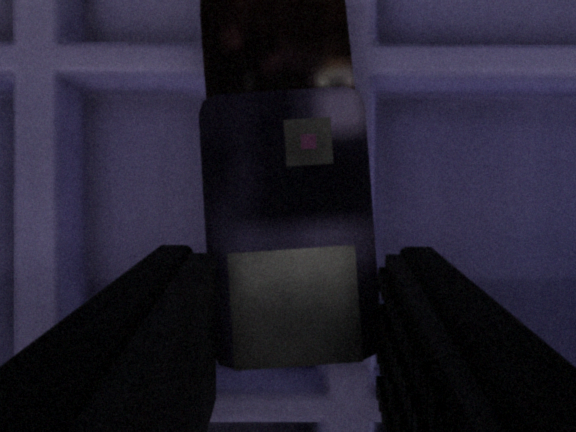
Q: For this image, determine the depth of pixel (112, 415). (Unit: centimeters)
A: Roughly 5.5 centimeters.
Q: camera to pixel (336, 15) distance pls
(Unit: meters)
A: Roughly 0.112 meters.
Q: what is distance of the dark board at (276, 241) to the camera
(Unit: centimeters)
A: Roughly 11.0 centimeters.
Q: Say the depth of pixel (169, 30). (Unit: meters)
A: Roughly 0.158 meters.
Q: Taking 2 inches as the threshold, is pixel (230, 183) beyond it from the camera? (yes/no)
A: Yes.
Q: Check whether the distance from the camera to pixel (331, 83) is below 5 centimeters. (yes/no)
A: No.
